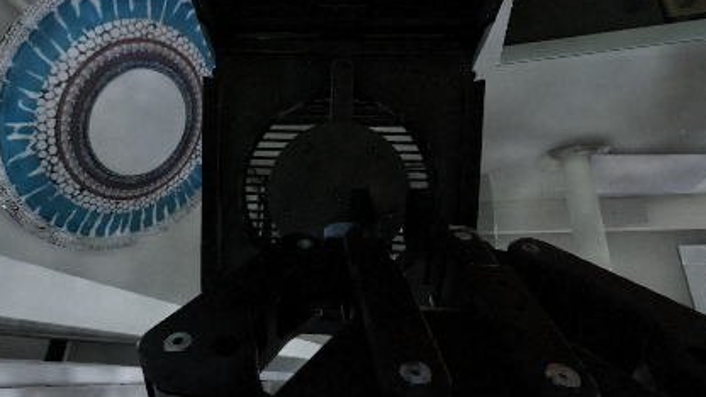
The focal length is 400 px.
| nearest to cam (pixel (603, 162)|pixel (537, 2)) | pixel (537, 2) |
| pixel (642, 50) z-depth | 29 inches |
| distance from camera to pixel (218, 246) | 10 inches |
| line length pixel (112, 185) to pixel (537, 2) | 33 inches |
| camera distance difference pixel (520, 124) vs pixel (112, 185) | 14 inches |
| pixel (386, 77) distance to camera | 10 inches |
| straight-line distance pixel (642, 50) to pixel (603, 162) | 15 inches |
